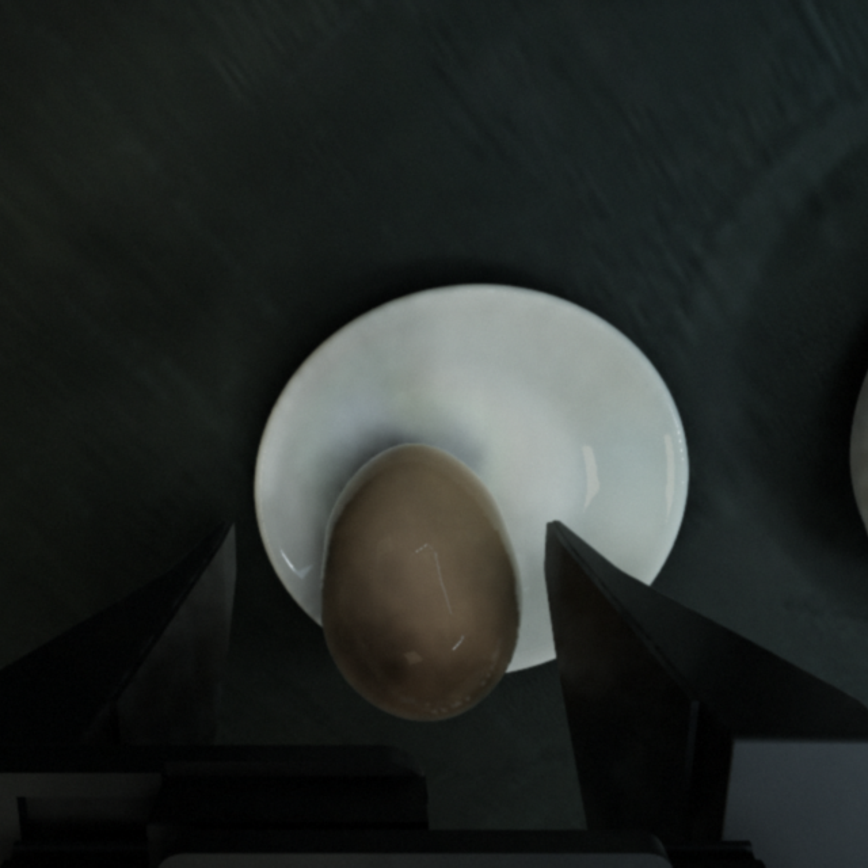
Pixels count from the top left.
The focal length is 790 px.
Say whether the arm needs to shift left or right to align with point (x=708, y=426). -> right
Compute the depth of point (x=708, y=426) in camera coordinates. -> 18.8 cm
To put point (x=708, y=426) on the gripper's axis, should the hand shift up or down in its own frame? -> up
